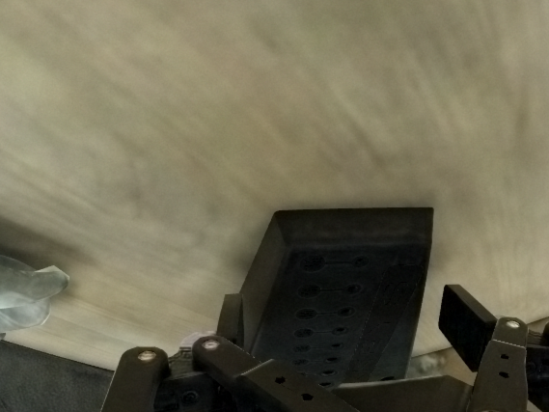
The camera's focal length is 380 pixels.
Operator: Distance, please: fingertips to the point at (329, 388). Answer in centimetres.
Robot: It's 8.6cm.
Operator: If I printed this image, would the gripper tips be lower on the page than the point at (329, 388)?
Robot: No.
